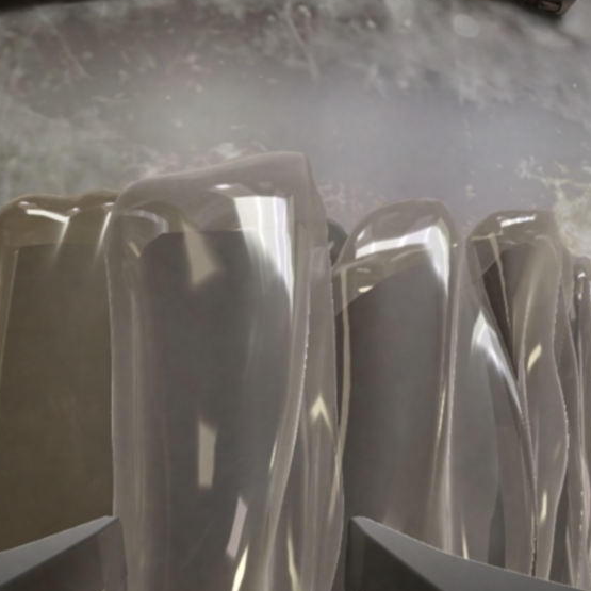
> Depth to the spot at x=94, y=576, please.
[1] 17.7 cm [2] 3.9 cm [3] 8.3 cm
3
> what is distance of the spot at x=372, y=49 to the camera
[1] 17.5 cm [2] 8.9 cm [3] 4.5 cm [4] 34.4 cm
4
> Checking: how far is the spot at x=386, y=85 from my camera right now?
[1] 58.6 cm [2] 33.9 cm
2
